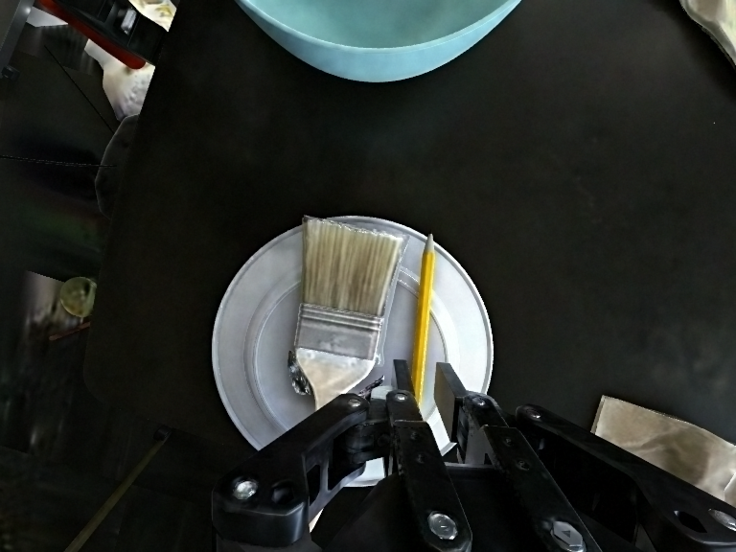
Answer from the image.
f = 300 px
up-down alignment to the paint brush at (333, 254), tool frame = 67 millimeters up
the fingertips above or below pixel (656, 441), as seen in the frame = above
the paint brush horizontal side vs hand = left
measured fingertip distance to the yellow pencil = 42 millimeters
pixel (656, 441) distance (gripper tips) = 177 millimeters
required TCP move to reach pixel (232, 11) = 111 millimeters left, 211 millimeters up and 41 millimeters forward
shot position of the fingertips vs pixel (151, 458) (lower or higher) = higher
